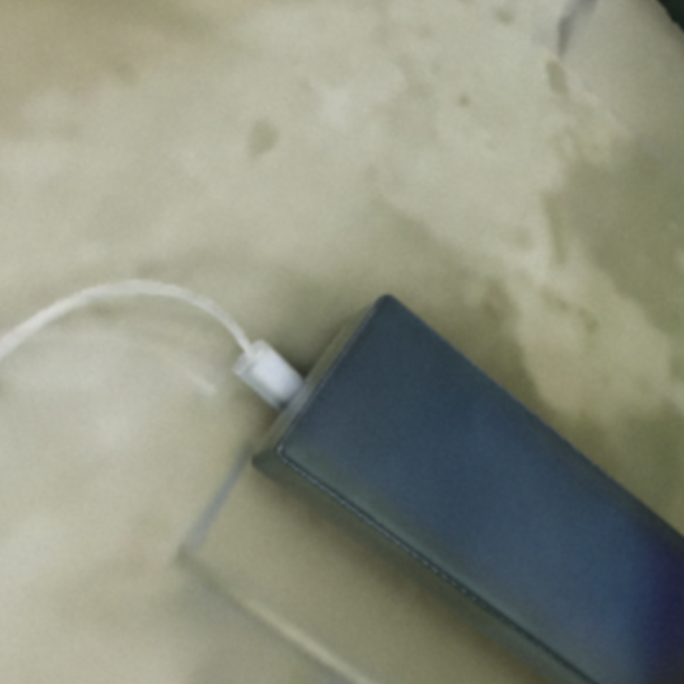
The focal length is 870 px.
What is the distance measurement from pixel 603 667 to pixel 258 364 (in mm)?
132

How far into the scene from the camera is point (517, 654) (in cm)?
27.1

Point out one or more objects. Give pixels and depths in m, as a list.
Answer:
- white cable (283, 390): 0.261 m

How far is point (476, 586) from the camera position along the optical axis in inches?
9.75

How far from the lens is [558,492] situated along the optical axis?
0.265 meters

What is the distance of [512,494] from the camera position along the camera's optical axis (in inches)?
10.19

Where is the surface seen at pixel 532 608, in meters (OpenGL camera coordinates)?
(0.056, -0.075, -0.252)

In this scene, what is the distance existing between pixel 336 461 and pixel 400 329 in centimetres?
4.4

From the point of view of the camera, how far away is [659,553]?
273mm

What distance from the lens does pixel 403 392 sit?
0.254 m

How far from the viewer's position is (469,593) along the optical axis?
0.247 metres

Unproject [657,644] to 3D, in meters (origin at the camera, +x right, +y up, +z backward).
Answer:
(0.096, -0.090, -0.264)

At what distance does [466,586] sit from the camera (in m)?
0.247

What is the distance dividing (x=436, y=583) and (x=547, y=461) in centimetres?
4.9
